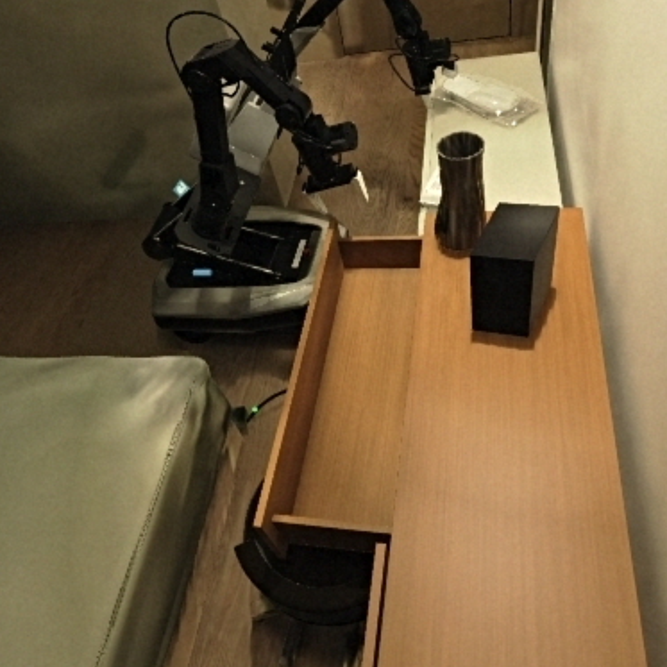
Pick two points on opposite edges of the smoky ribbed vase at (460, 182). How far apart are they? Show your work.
Real size ~ 23.3 cm
Opposite edges: (460, 130), (460, 250)
Size in pixels = 250 - 130 = 120 px
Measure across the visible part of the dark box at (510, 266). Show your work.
Real size ~ 22.6 cm
Opposite edges: (503, 334), (518, 204)
Size in pixels = sqrt((518 - 503)**2 + (334 - 204)**2) = 131 px
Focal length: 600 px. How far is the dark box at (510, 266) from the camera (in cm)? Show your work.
Depth = focal length * real size / size in pixels = 600 * 22.6 / 131 = 103.5 cm
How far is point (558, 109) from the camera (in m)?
1.708
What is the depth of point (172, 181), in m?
2.517
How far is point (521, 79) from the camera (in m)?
1.840
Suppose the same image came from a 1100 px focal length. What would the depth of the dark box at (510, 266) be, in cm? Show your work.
Depth = focal length * real size / size in pixels = 1100 * 22.6 / 131 = 189.8 cm
